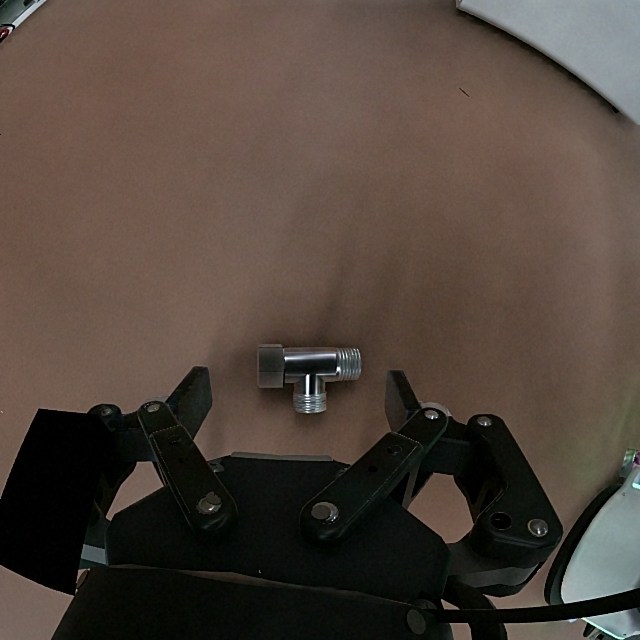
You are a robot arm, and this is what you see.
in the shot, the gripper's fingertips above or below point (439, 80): Below
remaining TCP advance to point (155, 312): 3.6 centimeters
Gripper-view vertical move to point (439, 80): Up
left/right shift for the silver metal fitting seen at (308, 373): 0.3 centimeters to the right
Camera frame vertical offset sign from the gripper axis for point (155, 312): Up
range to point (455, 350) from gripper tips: 11.3 centimeters
